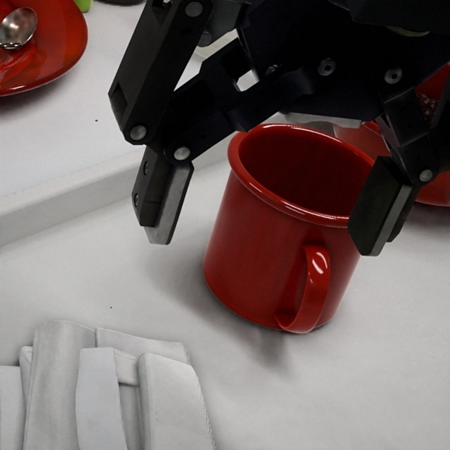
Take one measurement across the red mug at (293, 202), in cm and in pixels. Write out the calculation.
True size ≈ 11.5 cm
Endpoints: (267, 327), (310, 128)
Size in the image = √((310 − 267)² + (327 − 128)²) = 204 px
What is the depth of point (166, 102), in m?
0.399
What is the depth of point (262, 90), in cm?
40.2
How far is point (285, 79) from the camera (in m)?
0.402
